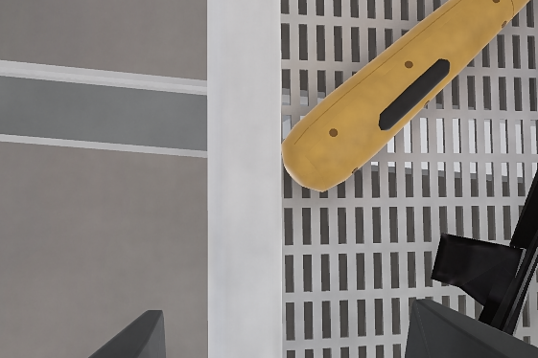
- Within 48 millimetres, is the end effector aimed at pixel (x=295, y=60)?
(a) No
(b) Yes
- b
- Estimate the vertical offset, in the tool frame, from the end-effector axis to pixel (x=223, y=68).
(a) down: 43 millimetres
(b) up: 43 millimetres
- b
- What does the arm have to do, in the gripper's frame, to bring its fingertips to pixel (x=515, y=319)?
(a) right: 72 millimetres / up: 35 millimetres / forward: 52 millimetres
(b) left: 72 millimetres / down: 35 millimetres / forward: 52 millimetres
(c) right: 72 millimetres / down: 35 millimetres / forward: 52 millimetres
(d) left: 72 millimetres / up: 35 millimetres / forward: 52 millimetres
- c
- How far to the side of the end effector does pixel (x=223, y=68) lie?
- left: 11 millimetres
